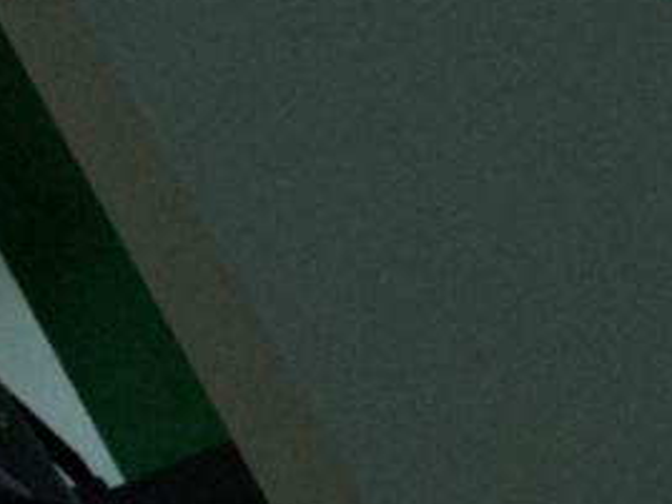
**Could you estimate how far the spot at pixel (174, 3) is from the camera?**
approx. 1.157 m

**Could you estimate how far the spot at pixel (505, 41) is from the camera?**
approx. 1.148 m

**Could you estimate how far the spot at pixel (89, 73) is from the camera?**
approx. 1.160 m

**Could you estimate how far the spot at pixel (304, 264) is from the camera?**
approx. 1.109 m

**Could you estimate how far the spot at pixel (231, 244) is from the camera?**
approx. 1.113 m

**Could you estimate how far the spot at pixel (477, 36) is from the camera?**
approx. 1.149 m

